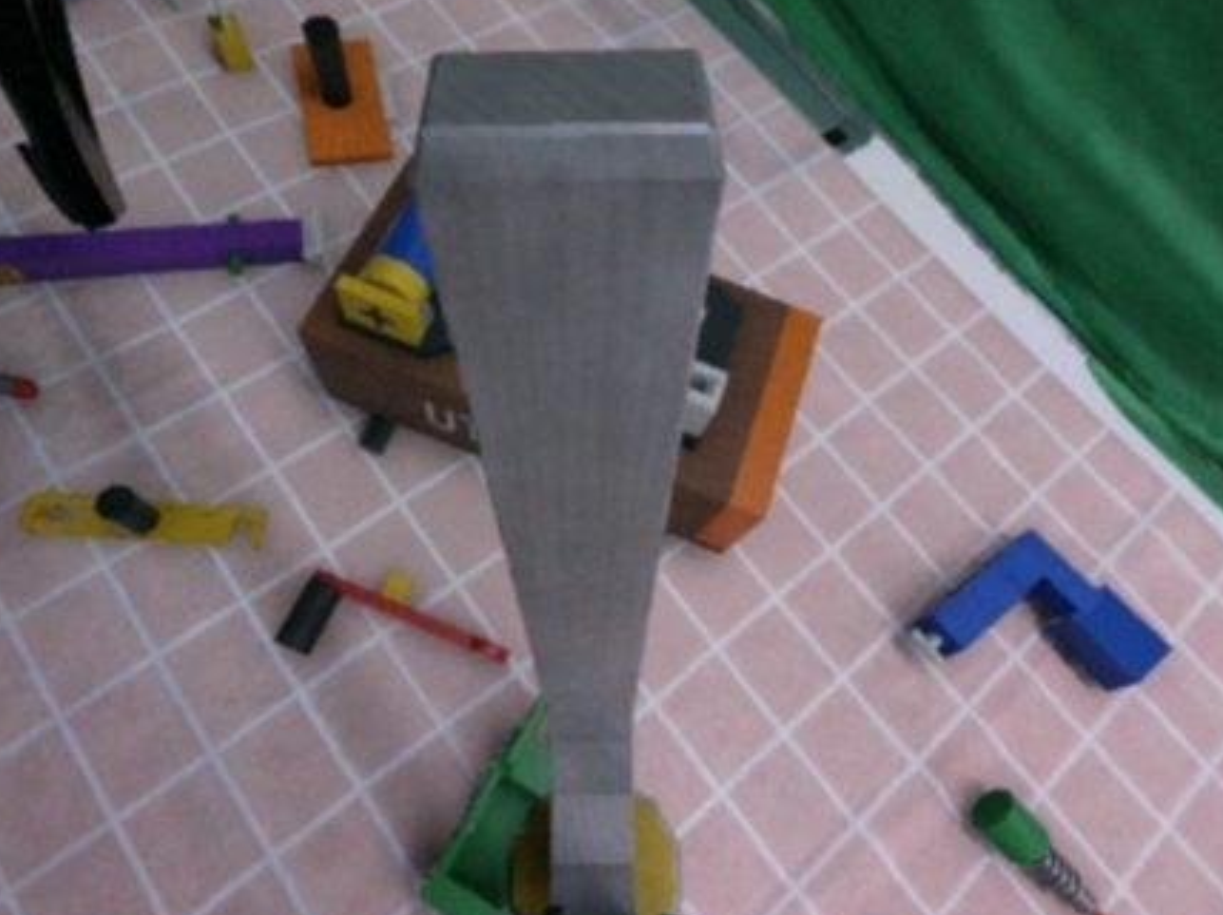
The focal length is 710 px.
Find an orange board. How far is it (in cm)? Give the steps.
Position in the image: (346, 126)
Edges: (299, 96), (387, 82)
Span in the image = sqrt((387 - 299)**2 + (96 - 82)**2) = 89 px
Physical span ~ 5.1 cm
Distance from the camera = focal length * physical span / span in the image = 710 * 5.1 / 89 = 40.7 cm
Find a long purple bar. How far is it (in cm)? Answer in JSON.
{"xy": [1, 252], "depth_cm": 34.0}
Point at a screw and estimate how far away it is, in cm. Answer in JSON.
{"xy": [990, 816], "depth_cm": 30.6}
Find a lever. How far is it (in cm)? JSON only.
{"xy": [315, 600], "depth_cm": 30.1}
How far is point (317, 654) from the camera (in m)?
0.308
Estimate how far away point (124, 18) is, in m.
0.423
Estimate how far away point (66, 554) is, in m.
0.309
